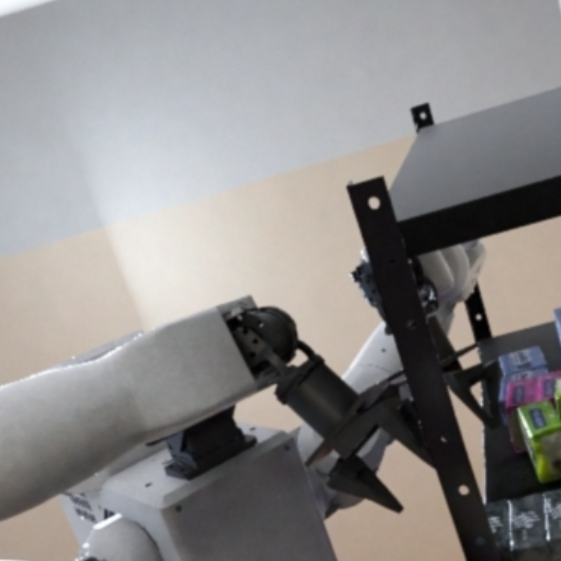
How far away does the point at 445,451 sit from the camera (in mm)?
802

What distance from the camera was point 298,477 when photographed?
44.66 inches

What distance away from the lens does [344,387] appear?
940mm

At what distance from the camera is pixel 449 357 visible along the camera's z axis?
44.09 inches

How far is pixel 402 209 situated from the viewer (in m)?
0.818

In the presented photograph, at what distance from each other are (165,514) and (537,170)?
547mm

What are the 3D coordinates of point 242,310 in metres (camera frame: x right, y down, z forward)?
(-0.036, 0.030, 0.950)

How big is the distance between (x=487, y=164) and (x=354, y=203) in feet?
0.735

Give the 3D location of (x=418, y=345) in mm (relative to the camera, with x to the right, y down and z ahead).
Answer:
(112, 53, 782)

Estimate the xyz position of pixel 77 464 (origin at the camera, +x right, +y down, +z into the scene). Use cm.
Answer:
(-17.1, 15.6, 82.7)

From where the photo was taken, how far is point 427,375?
788 millimetres

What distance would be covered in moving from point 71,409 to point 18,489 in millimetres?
78

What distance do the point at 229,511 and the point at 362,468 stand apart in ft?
0.658

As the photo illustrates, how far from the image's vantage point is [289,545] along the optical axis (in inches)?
44.30

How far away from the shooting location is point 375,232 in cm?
76.6

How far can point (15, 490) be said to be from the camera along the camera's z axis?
2.609 ft

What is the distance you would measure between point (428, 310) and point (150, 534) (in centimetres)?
41.9
